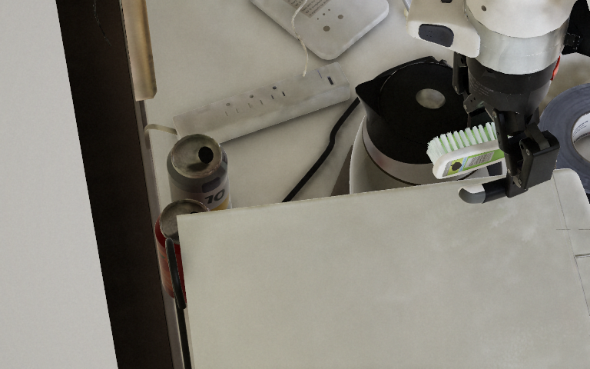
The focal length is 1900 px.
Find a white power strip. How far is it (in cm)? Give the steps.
Pixel: (210, 120)
Edges: (255, 89), (268, 126)
Span in the image = sqrt((268 - 255)^2 + (126 - 89)^2) = 39 px
Real span ≈ 4.5 cm
Depth = focal length * real span / span in the image = 1900 * 4.5 / 39 = 219.2 cm
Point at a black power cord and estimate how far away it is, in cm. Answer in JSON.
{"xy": [317, 165], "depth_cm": 213.8}
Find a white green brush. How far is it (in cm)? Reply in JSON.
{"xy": [472, 145], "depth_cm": 169.4}
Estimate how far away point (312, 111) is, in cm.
219.5
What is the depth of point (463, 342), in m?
1.68
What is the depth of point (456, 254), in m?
1.73
